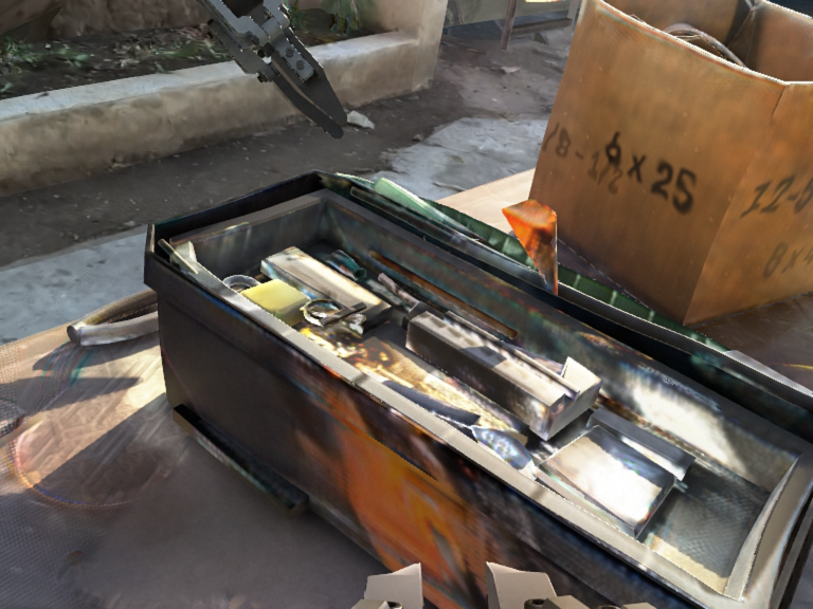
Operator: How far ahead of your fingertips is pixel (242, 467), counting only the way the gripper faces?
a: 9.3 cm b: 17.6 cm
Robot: b
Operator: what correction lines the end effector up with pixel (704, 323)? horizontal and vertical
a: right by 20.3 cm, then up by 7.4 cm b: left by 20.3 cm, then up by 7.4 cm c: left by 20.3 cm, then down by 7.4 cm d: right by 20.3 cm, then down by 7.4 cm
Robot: a
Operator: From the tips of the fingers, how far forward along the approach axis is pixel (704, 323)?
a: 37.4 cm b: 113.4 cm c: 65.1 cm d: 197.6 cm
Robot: a
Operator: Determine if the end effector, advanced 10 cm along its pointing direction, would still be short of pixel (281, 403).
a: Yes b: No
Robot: a
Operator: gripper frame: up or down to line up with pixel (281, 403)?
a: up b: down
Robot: a
